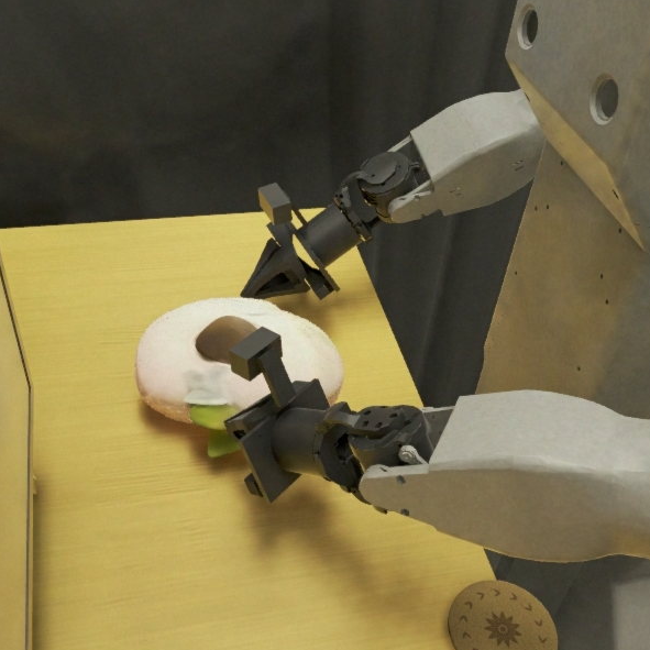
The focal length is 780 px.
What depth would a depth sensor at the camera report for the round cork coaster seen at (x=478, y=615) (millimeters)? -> 705
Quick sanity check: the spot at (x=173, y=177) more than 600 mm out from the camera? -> yes
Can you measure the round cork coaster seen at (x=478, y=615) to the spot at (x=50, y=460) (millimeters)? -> 451
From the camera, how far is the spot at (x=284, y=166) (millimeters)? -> 1327
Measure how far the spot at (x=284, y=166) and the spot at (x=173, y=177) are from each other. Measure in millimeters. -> 188
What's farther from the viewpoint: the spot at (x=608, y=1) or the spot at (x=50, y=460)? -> spot at (x=50, y=460)
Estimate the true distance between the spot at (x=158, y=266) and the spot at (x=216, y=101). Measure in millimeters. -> 360
